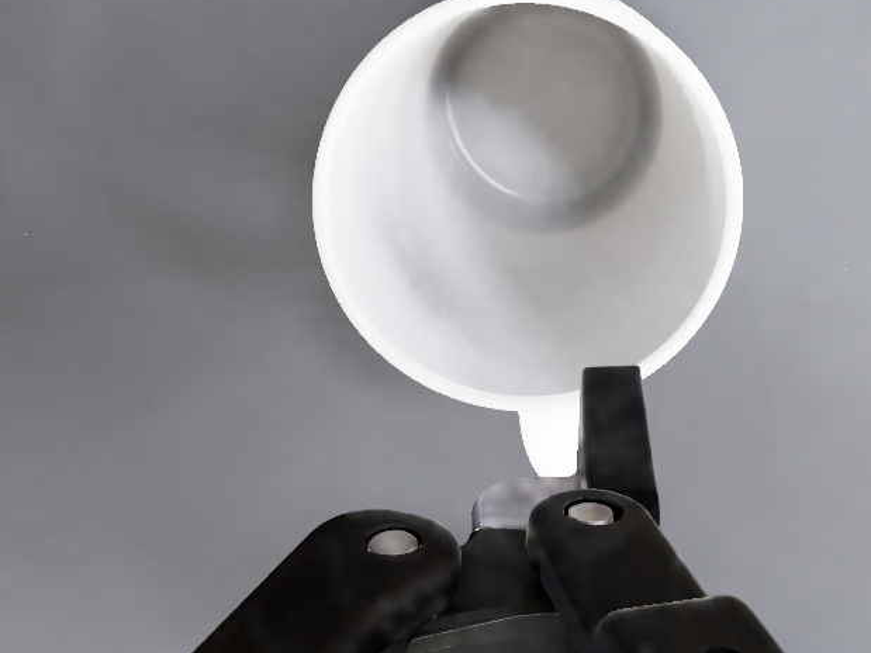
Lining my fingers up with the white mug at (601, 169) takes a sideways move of 1.8 cm left.
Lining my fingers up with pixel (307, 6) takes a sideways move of 10.1 cm left.
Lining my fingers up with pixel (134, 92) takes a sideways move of 15.2 cm left.
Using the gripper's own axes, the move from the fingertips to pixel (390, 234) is 6.9 cm left, 1.1 cm down and 12.8 cm forward.
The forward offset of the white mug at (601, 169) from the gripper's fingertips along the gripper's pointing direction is 20.5 cm.
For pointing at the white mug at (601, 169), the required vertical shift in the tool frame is down.
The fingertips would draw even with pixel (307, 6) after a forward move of 21.4 cm.
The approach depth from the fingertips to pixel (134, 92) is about 21.4 cm.
